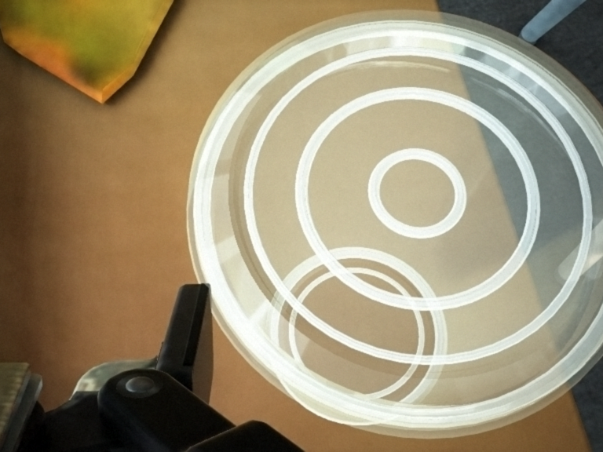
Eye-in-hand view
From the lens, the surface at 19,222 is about 28 centimeters away.
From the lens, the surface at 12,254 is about 28 centimeters away.
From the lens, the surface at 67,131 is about 30 centimeters away.
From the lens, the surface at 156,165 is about 30 centimeters away.
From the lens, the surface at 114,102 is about 31 centimeters away.
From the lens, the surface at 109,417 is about 10 centimeters away.
